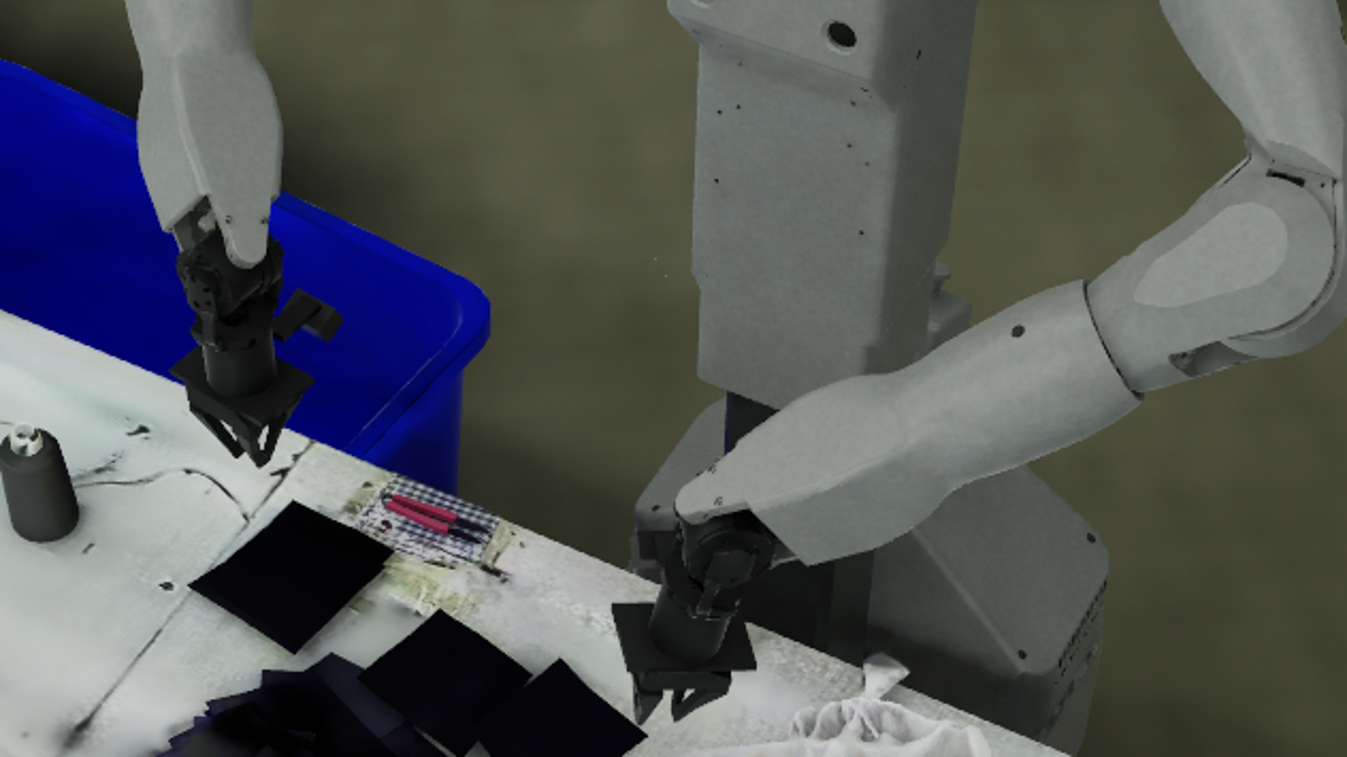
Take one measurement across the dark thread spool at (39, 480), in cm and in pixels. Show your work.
Actual size: about 5.9 cm
Opposite edges: (4, 490), (70, 473)
Size in the image = sqrt((70 - 4)^2 + (490 - 473)^2) = 68 px
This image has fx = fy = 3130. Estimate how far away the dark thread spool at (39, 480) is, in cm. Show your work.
Distance = focal length * actual size / size in the image = 3130 * 5.9 / 68 = 271.6 cm
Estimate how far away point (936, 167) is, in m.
2.664
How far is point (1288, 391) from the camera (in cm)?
394.6
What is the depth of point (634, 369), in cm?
398.6
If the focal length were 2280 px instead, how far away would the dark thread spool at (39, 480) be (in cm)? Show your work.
Distance = focal length * actual size / size in the image = 2280 * 5.9 / 68 = 197.8 cm
